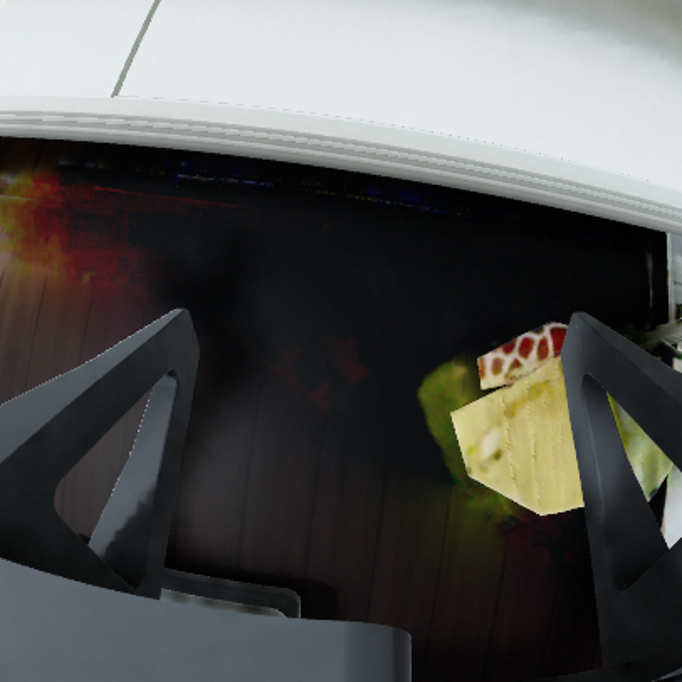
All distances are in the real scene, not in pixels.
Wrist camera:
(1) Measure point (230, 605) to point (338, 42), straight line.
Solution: Approx. 0.755 meters.
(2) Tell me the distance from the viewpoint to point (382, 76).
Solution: Approx. 0.285 meters.
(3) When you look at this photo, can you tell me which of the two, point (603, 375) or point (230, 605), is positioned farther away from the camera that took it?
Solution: Point (230, 605).
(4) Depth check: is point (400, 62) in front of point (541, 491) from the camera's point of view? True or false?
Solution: True.
